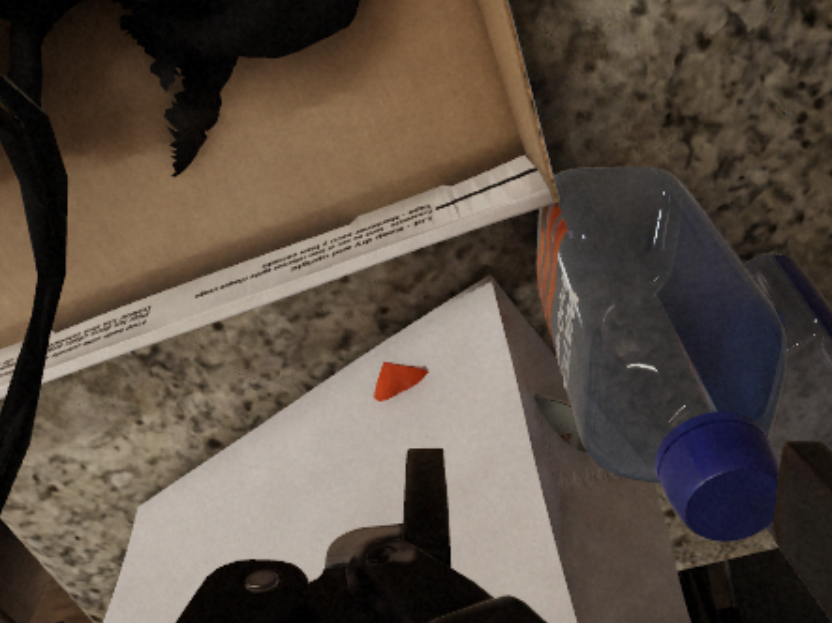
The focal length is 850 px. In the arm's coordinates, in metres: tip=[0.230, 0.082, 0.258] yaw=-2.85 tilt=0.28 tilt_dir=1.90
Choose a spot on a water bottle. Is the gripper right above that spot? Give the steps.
Water bottle: pixel (633, 303)
Going straight down, the gripper lands at: (512, 130)
Offset right in the image ≈ 0.026 m
Offset up in the image ≈ -0.012 m
Image right, in the arm's axes = (cos(yaw), sin(yaw)) = (cos(-2.85), sin(-2.85)) = (-0.958, -0.287)
Image up, in the arm's axes = (-sin(yaw), cos(yaw)) = (0.287, -0.958)
Move = offset right * image right + offset up * image up = 0.026 * (-0.958, -0.287) + (-0.012) * (0.287, -0.958) = (-0.028, 0.004) m
Goal = tip + move = (0.230, 0.082) + (-0.028, 0.004) = (0.202, 0.086) m
Distance to move = sqrt((-0.028)^2 + 0.004^2) = 0.028 m
Lined up (within 0.02 m)? 0.028 >= 0.02, so no
